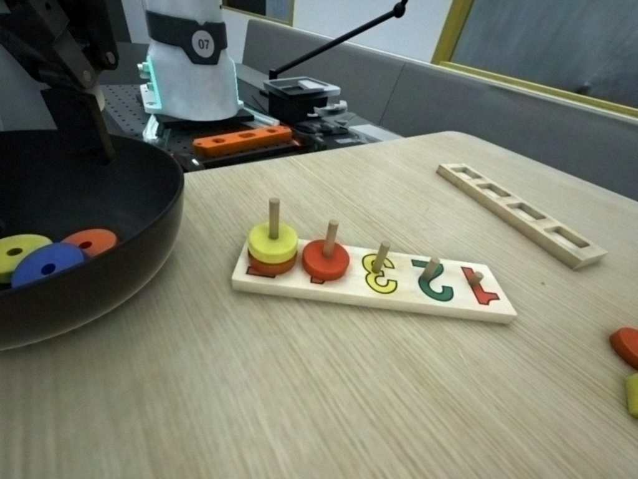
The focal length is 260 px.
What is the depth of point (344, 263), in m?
0.197
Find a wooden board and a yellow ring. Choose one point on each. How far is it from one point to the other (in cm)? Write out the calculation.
Wooden board: pixel (437, 279), depth ≈ 21.5 cm
Yellow ring: pixel (281, 249), depth ≈ 18.3 cm
Difference in the image plane ≈ 12.5 cm
Depth difference = 21.5 - 18.3 = 3.2 cm
Straight-line distance = √(difference in the image plane² + depth difference²) = √(12.5² + 3.2²) = 12.9 cm
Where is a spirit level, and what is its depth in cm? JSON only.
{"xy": [284, 133], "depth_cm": 51.6}
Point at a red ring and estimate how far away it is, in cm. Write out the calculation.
Location: (316, 262)
Edge pixels: (302, 254), (348, 266)
Span in pixels = √((348 - 302)² + (266 - 254)²) = 48 px
True span ≈ 3.5 cm
Distance from the camera = focal length × true span / span in pixels = 260 × 3.5 / 48 = 19.0 cm
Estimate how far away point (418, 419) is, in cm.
14.6
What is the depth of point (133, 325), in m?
0.161
